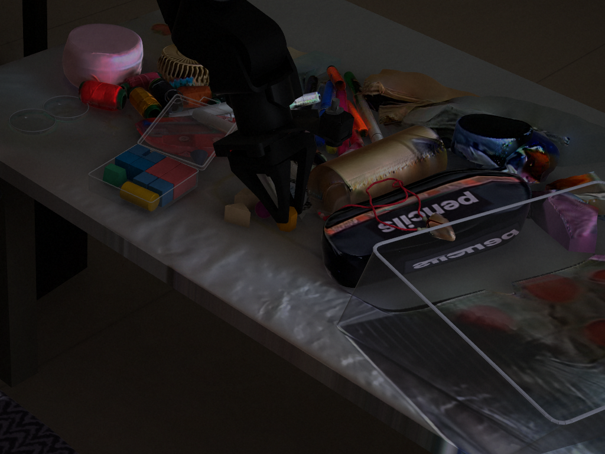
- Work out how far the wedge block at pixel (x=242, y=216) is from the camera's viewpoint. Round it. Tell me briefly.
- About 1.3 meters.
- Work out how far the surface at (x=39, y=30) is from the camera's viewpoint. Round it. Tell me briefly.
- About 2.2 meters.
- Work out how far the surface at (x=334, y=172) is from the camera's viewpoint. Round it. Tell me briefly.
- About 1.3 meters.
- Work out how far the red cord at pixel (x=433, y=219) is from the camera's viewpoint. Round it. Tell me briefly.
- About 1.2 meters.
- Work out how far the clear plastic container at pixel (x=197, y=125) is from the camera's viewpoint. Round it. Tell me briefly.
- About 1.4 meters.
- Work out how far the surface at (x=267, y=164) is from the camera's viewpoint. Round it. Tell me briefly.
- About 1.2 meters.
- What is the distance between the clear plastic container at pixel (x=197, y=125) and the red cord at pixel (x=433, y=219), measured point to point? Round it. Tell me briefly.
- Somewhere around 0.3 meters.
